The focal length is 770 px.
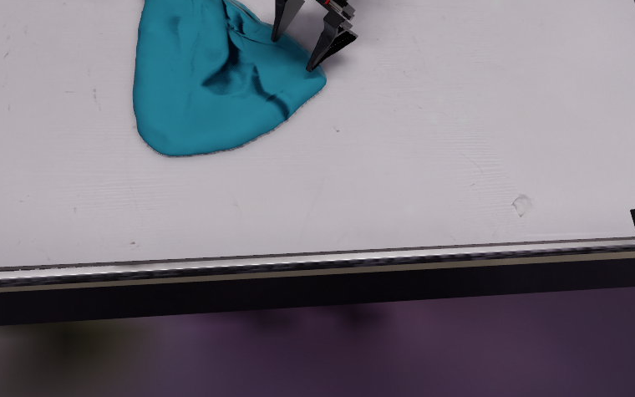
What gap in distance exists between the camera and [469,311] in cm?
98.1

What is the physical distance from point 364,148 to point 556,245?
288 millimetres

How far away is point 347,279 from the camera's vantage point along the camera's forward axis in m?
1.764

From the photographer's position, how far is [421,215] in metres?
1.010

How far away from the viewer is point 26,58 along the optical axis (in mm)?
1015

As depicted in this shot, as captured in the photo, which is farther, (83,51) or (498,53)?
(498,53)

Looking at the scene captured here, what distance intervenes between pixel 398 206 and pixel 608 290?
0.302m

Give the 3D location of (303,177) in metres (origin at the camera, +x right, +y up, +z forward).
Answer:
(-0.018, 0.027, 1.006)

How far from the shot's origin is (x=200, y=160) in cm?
99.3

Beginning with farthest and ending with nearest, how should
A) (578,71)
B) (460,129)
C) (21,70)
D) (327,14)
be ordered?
(578,71), (460,129), (21,70), (327,14)

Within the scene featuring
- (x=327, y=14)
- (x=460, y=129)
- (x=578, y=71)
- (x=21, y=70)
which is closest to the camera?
(x=327, y=14)

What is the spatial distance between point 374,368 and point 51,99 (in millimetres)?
534

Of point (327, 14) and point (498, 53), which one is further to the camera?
point (498, 53)

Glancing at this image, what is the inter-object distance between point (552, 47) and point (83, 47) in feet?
2.227

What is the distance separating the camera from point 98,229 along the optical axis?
36.79 inches

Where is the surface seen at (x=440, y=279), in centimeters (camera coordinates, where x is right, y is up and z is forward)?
(28.7, -18.9, 179.9)

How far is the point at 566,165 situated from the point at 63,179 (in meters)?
0.673

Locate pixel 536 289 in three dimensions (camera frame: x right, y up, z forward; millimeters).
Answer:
(519, -216, 1826)

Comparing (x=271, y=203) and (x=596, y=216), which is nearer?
(x=271, y=203)

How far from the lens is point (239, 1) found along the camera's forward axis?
1.105 m

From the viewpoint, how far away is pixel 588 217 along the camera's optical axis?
3.435 ft

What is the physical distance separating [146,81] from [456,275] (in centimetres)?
101.9

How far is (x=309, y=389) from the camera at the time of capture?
2.985ft
